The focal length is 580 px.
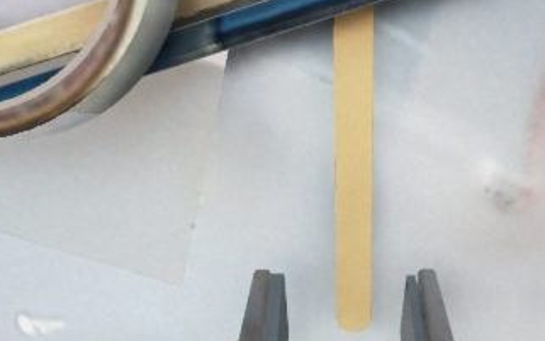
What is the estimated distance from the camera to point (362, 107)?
0.477 feet

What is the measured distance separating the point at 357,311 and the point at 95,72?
0.089 metres

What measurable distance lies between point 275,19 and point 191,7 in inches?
0.85

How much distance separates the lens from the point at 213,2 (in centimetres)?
14.3

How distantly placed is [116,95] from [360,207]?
2.55 inches

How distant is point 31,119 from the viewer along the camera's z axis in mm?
126

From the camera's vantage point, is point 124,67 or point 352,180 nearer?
point 124,67

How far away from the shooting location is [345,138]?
0.484ft

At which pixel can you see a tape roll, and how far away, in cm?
(128, 39), 12.2 cm

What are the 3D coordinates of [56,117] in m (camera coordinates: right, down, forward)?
(-0.044, -0.010, 0.127)

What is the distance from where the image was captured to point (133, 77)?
13.6 cm

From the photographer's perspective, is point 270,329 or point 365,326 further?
point 365,326

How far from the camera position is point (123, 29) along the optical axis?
12.2 cm

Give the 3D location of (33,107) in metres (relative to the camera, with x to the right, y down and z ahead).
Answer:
(-0.048, -0.012, 0.126)

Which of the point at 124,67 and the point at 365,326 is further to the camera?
the point at 365,326

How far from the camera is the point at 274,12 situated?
135mm

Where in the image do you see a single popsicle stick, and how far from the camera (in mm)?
[350, 290], 156 mm

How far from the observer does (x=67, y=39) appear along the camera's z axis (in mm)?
148
